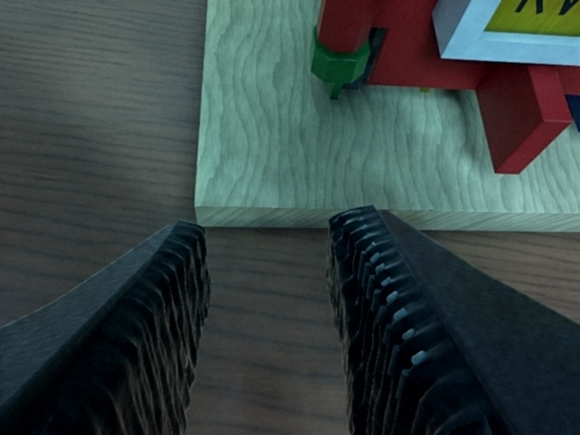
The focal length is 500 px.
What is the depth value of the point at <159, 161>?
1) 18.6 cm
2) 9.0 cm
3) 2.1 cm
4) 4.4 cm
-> 1) 18.6 cm
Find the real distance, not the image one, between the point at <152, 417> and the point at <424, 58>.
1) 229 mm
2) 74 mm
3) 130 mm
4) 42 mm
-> 3) 130 mm
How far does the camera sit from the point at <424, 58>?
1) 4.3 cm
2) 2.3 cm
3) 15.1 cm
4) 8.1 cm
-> 3) 15.1 cm
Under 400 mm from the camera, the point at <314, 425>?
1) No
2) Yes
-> 2) Yes
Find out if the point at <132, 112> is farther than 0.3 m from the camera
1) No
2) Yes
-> 1) No
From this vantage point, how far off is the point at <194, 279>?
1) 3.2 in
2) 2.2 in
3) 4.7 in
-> 1) 3.2 in
